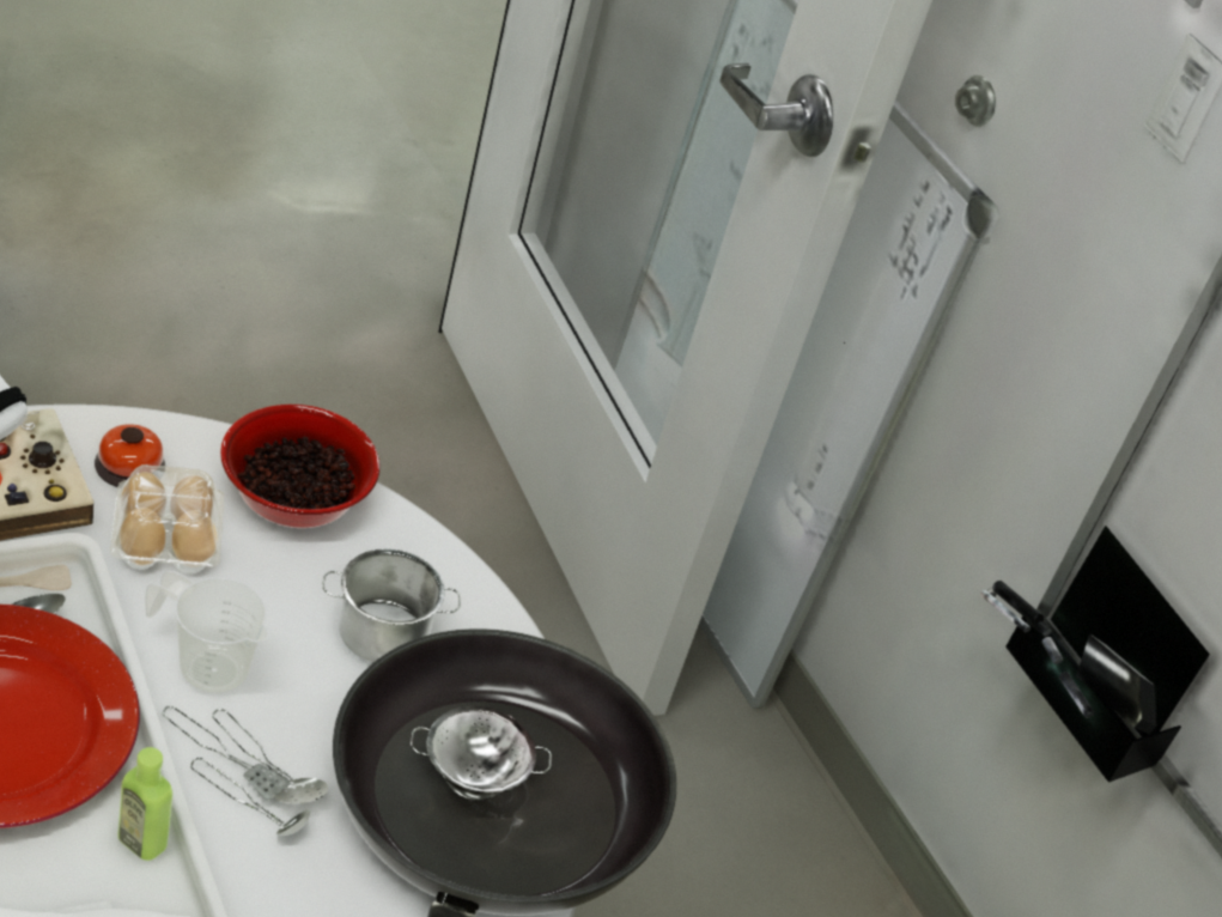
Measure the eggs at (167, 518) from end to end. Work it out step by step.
Real size ≈ 10.6 cm
Endpoints: (113, 514), (222, 523)
Apparent size = √((222 − 113)² + (523 − 514)²) = 109 px
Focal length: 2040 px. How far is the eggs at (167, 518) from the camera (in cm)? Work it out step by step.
Distance = focal length × real size ÷ apparent size = 2040 × 10.6 ÷ 109 = 198.4 cm
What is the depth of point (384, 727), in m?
1.898
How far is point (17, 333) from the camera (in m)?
3.321
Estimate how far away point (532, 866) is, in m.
1.819
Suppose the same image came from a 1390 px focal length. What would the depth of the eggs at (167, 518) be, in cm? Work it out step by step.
Distance = focal length × real size ÷ apparent size = 1390 × 10.6 ÷ 109 = 135.2 cm
